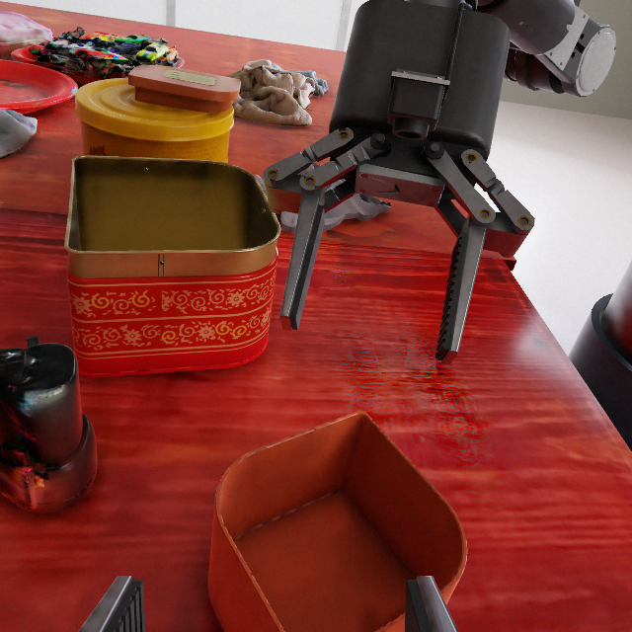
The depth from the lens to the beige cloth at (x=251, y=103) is 83.9 centimetres.
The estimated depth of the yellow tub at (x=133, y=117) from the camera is 49.8 centimetres.
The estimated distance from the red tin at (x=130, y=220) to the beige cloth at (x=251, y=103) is 43.7 centimetres.
